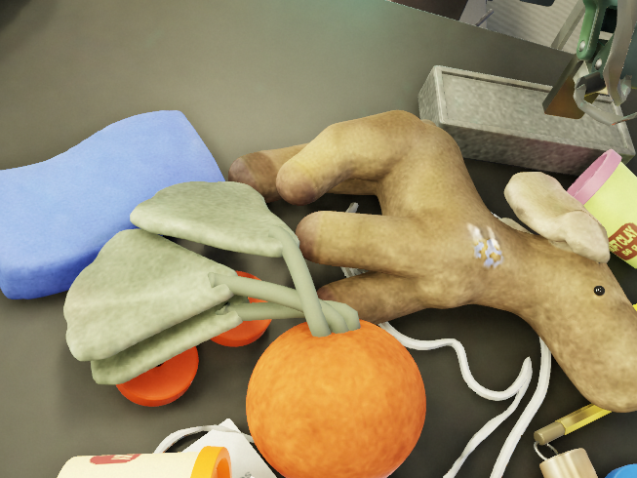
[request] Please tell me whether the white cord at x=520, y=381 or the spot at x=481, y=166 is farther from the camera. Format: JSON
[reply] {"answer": "spot at x=481, y=166"}
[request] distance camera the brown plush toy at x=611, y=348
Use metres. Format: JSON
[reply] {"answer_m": 0.322}
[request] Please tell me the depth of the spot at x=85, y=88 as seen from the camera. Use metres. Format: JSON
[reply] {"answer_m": 0.401}
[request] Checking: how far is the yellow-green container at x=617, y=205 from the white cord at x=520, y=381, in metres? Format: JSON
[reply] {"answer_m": 0.115}
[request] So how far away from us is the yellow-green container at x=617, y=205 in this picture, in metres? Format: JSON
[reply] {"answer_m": 0.386}
